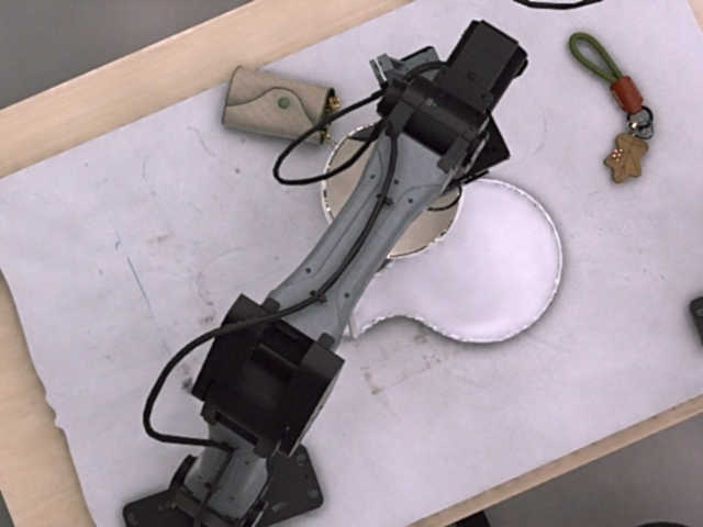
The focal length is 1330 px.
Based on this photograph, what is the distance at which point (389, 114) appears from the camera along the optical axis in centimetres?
105.6

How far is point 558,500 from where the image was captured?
1.991m

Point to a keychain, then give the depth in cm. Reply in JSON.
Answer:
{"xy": [625, 93], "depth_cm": 140.4}

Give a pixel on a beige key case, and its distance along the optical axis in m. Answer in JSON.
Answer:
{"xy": [249, 104], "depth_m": 1.395}

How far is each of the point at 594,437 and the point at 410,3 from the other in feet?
1.636

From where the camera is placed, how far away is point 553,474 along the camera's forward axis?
54.70 inches

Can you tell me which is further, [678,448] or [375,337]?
[678,448]

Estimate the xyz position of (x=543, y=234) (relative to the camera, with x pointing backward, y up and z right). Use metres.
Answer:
(-1.386, 0.030, 0.199)

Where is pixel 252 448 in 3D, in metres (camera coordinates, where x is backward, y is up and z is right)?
(-1.057, -0.147, -0.079)

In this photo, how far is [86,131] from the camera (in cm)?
144.4

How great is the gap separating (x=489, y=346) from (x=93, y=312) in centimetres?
41.6

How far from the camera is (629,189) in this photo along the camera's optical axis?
55.26 inches

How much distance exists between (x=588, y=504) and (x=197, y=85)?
36.75 inches

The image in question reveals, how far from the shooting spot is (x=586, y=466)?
199.6 cm

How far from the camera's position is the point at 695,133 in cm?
140.9

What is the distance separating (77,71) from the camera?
82.18 inches

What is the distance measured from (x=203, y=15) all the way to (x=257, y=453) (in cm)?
118.2

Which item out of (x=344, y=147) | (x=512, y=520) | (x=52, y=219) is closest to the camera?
(x=344, y=147)

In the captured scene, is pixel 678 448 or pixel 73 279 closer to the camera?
pixel 73 279
